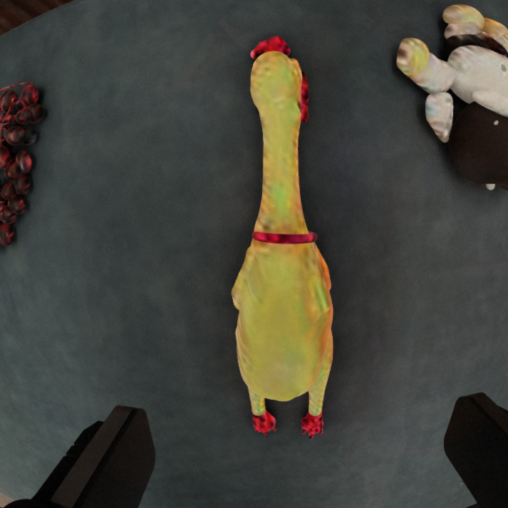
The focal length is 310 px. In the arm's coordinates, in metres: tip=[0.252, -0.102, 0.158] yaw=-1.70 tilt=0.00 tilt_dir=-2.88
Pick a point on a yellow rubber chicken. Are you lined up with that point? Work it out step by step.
Yellow rubber chicken: at (273, 353)
Spot straight below the gripper: (285, 308)
Gap right in the picture ≈ -0.008 m
Gap up in the picture ≈ -0.027 m
Picture right, in the arm's axes = (cos(yaw), sin(yaw)) = (cos(-1.70), sin(-1.70)) = (-0.129, -0.992)
Picture up, in the arm's axes = (-sin(yaw), cos(yaw)) = (0.992, -0.129)
Move = gap right × picture right + gap up × picture up = -0.008 × (-0.129, -0.992) + (-0.027) × (0.992, -0.129) = (-0.026, 0.011) m
Target = tip + move = (0.252, -0.102) + (-0.026, 0.011) = (0.226, -0.091) m
Length of the move = √((-0.026)² + 0.011²) = 0.028 m
Lined up (within 0.02 m)? 0.028 ≥ 0.02, so no
